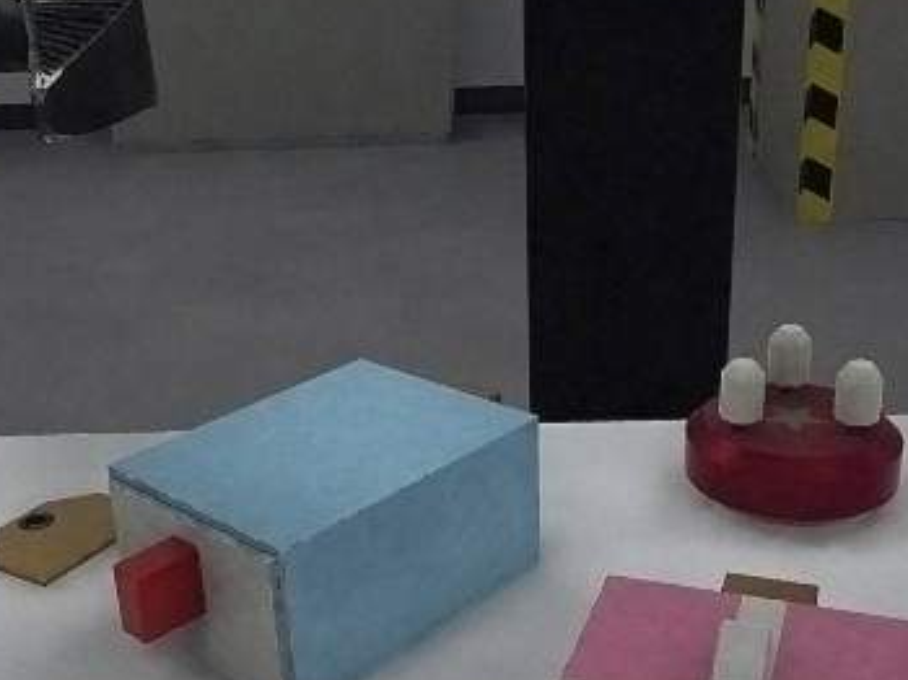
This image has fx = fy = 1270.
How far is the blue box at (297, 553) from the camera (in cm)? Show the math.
Actual span: about 13.5 cm
Edges: (122, 627), (539, 452)
Span in pixels = sqrt((539 - 122)^2 + (627 - 452)^2) = 452 px
Distance from the camera = focal length * actual span / span in pixels = 1270 * 13.5 / 452 = 37.9 cm
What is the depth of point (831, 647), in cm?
27.6
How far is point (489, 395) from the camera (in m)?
0.420
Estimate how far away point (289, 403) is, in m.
0.410
